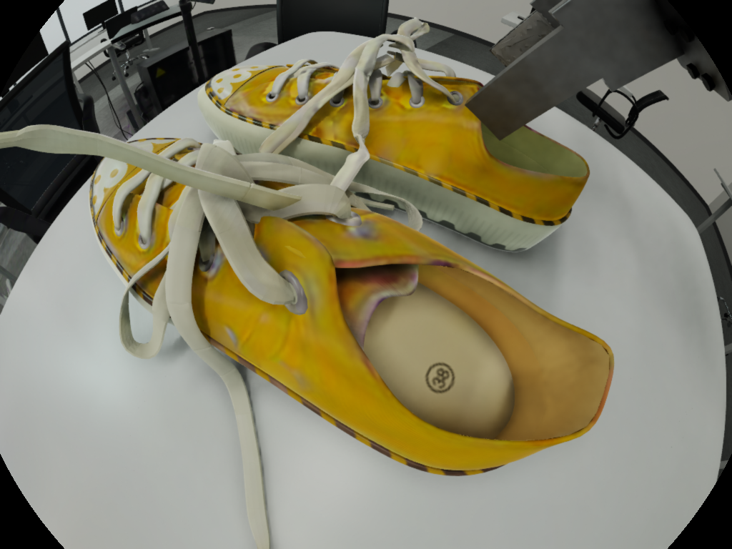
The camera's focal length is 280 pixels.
distance from camera to pixel (400, 137):
116 mm.
distance from camera to pixel (377, 250):
60 mm.
distance from camera to pixel (497, 114):
68 mm.
distance from camera to pixel (341, 427):
73 mm.
